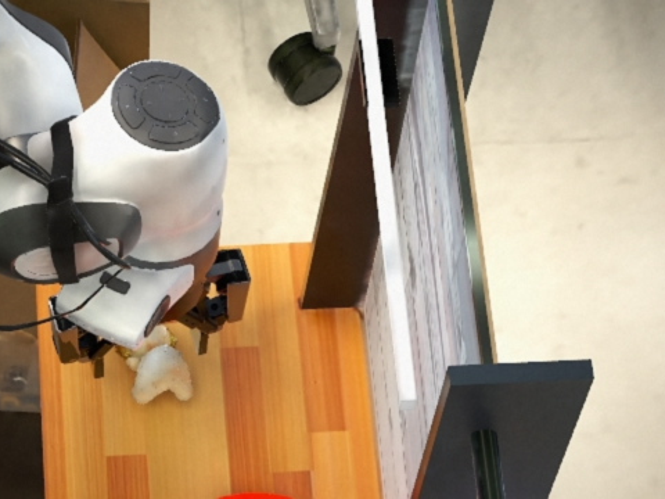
Q1. Is it the spot at pixel <227, 69> or the spot at pixel <358, 455> that's farther from the camera?
A1. The spot at pixel <227, 69> is the farther one.

Q2. Depth order question: does the spot at pixel <279, 365> come after the spot at pixel <182, 117> going away from the camera?
A2. Yep.

Q3. depth from camera for the spot at pixel <313, 302>
In metres, please.
A3. About 2.09 metres.

